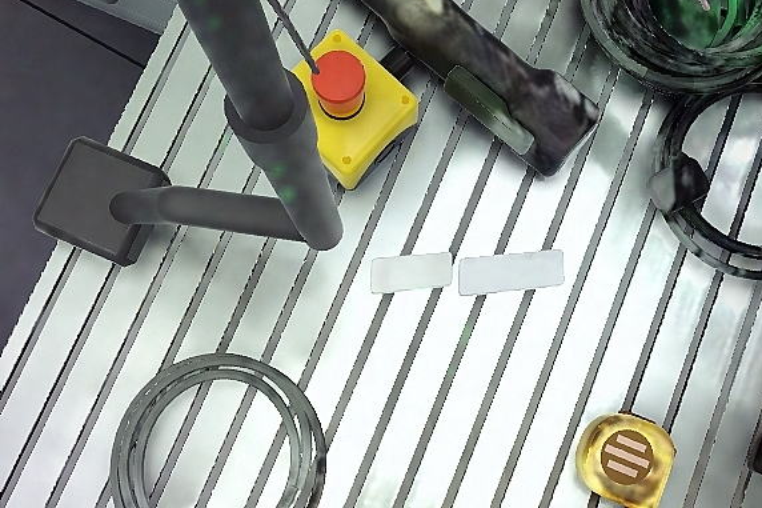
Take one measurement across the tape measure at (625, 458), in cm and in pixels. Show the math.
Actual span ≈ 6.0 cm
Edges: (579, 440), (668, 475)
Span in pixels = √((668 − 579)² + (475 − 440)²) = 96 px
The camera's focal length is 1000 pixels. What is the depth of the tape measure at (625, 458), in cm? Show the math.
Distance = focal length × actual span / span in pixels = 1000 × 6.0 / 96 = 62.5 cm
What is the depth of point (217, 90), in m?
0.720
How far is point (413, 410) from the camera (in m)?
0.677
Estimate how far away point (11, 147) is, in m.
1.495
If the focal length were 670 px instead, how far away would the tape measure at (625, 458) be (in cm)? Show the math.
Distance = focal length × actual span / span in pixels = 670 × 6.0 / 96 = 41.9 cm
